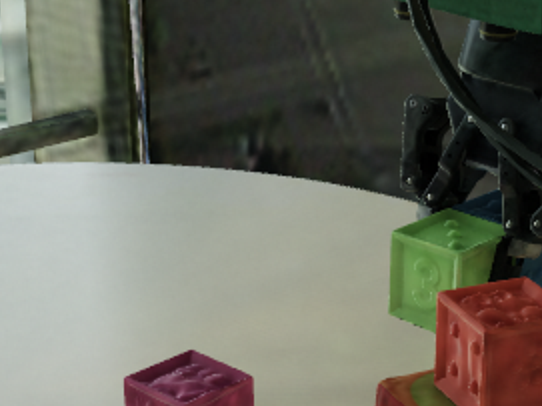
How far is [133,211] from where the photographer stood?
144.4 centimetres

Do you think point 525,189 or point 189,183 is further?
point 189,183

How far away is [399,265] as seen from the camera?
106.8cm

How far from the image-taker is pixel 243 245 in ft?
4.498

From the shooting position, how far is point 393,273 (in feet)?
3.512

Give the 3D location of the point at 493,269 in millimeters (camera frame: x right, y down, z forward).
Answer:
(130, 39, 1055)

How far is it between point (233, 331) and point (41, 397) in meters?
0.156

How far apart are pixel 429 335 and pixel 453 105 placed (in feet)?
0.638

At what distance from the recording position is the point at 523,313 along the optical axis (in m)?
0.917

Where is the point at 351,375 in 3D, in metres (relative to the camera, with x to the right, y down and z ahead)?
(0.052, 0.111, 1.154)

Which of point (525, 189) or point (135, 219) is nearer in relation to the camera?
point (525, 189)

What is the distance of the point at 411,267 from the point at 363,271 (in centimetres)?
25.8

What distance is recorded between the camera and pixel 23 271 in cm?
132.6

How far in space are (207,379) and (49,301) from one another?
0.892 feet

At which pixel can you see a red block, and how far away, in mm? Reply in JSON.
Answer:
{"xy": [531, 339], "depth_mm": 907}

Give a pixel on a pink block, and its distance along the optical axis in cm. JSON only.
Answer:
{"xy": [199, 403], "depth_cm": 99.8}

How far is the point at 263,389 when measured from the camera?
3.726 ft

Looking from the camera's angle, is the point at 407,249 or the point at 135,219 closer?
the point at 407,249

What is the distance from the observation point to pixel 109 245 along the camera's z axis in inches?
54.09
